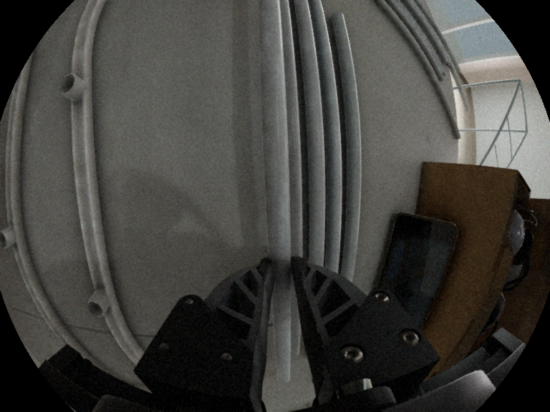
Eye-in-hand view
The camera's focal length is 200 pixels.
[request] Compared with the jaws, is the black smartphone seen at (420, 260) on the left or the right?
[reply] right
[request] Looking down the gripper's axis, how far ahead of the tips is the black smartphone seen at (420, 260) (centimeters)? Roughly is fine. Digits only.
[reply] 4
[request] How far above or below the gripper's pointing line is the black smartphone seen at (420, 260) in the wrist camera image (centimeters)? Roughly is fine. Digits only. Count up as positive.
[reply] -3
